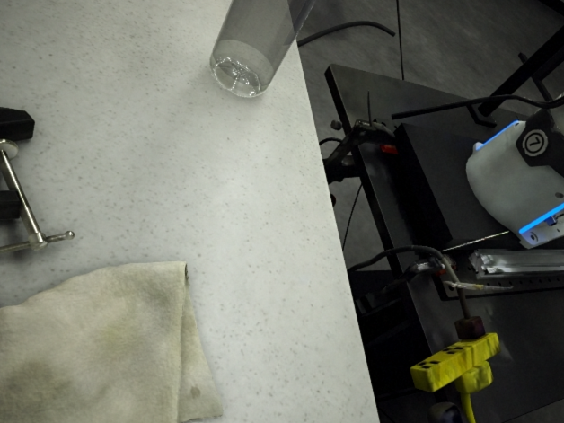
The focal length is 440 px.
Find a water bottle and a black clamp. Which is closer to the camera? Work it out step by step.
Water bottle: pixel (255, 29), depth ≈ 42.8 cm
Black clamp: pixel (19, 120), depth ≈ 32.7 cm
Compare the depths: 32.7 < 42.8
Closer: black clamp
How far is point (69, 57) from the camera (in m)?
0.41
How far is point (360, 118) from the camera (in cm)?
68.9
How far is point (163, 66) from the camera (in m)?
0.46
